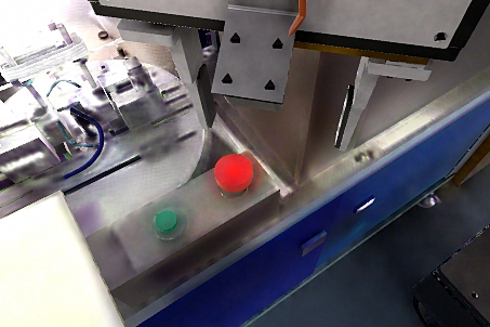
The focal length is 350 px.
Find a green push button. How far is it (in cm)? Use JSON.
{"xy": [163, 221], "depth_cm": 32.8}
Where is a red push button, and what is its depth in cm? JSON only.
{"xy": [240, 178], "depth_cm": 34.0}
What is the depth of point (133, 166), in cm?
38.6
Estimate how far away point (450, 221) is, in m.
1.037
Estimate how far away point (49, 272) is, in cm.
23.9
